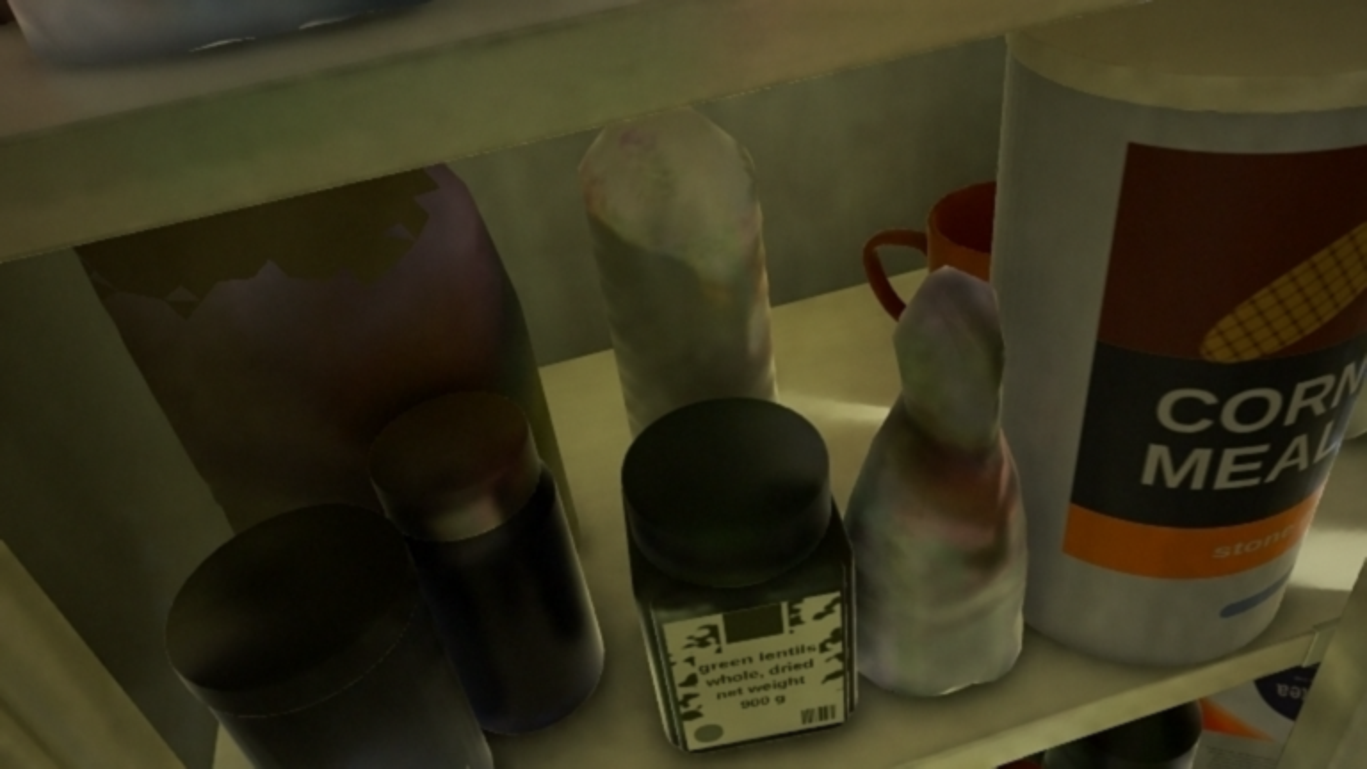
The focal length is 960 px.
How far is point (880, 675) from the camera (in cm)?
37.8
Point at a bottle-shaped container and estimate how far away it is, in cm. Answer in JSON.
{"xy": [935, 529], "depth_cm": 32.2}
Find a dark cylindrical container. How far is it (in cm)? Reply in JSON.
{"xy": [374, 677], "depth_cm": 28.7}
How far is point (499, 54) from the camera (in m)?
0.17
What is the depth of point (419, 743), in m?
0.31
